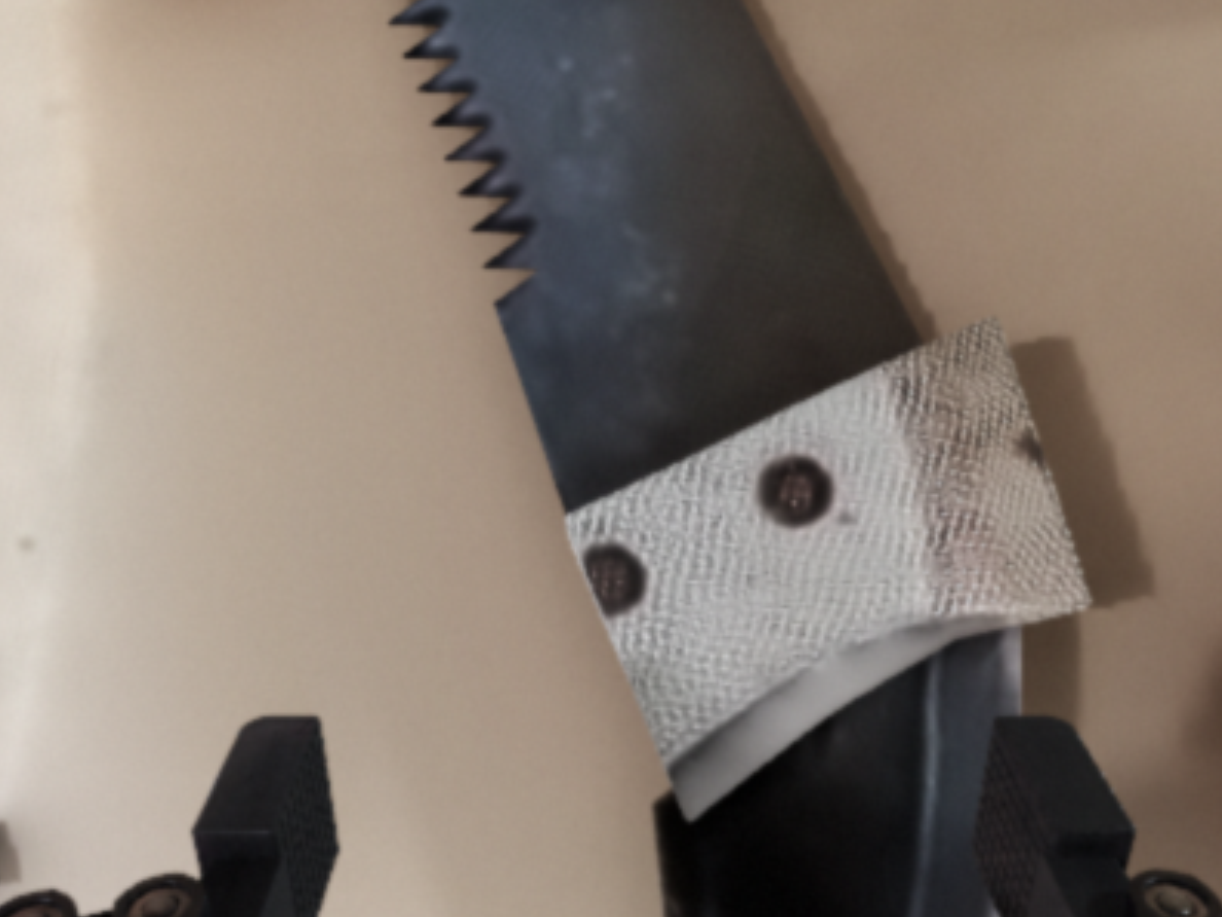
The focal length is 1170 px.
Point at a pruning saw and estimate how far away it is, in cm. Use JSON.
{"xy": [692, 260], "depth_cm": 19.3}
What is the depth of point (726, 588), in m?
0.168
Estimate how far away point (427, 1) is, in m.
0.200
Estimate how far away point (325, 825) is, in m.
0.123
